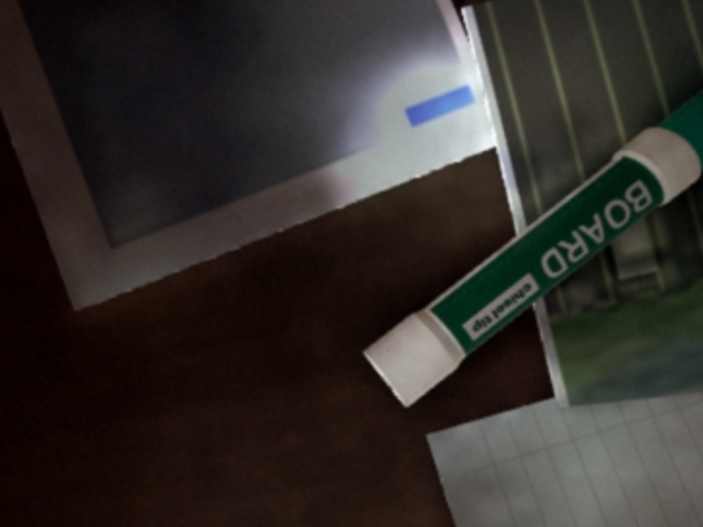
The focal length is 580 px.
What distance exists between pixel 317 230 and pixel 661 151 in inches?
3.41

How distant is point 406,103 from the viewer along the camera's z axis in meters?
0.16

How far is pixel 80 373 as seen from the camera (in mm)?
152

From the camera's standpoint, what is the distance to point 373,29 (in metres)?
0.17

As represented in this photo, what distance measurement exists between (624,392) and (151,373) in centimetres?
12.6

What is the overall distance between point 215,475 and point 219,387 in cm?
2.4

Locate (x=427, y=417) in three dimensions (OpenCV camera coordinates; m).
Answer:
(0.020, 0.042, 0.160)

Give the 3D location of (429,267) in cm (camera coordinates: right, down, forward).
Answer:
(2.1, 0.1, 16.4)

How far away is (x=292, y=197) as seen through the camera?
0.16m

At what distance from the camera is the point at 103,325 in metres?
0.15

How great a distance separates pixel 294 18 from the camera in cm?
16.3

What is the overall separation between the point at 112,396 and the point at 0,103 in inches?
3.43

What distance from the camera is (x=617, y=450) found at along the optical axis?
0.513 feet

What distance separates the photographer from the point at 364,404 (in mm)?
159
